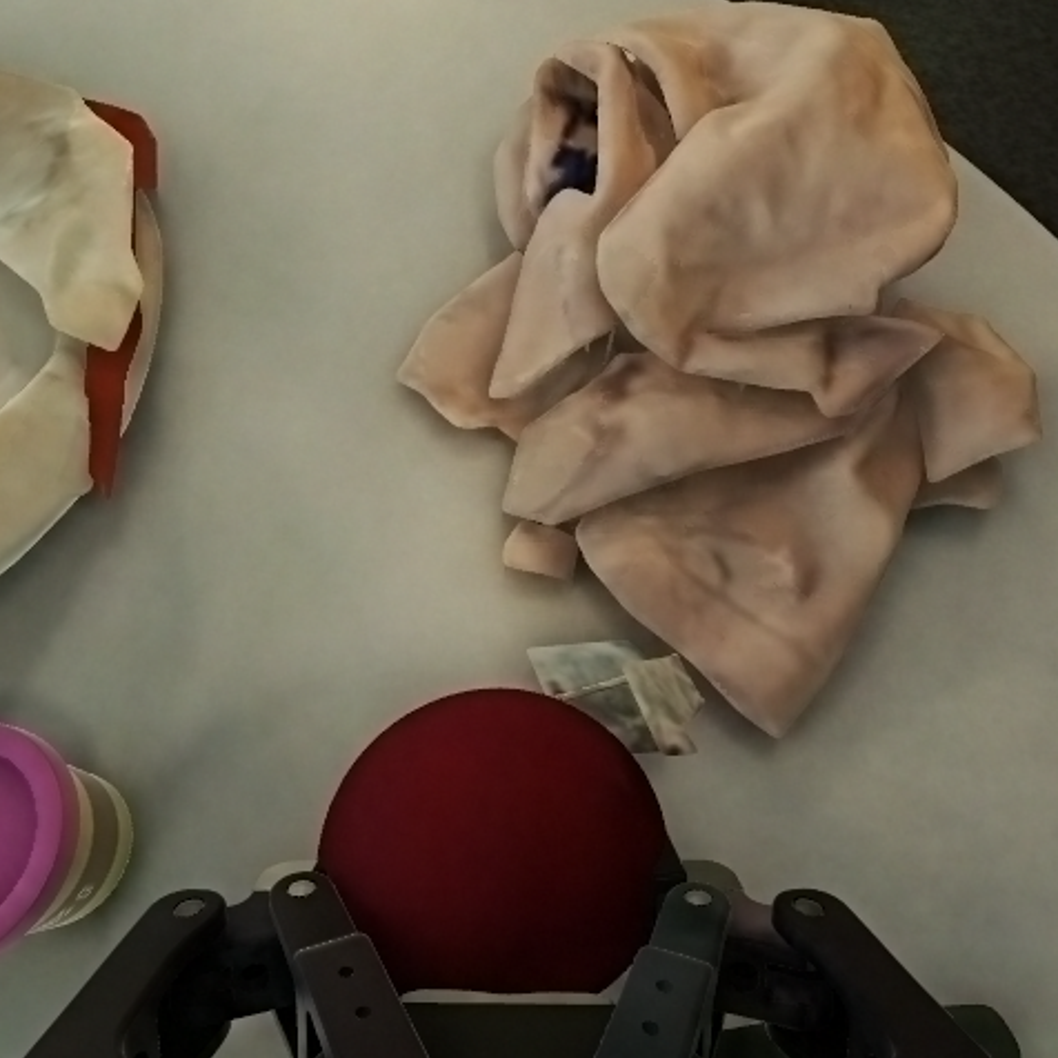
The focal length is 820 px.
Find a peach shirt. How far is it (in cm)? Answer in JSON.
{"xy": [710, 238], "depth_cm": 23.3}
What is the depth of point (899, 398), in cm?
24.8
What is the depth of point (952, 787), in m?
0.230
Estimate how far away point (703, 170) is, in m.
0.229
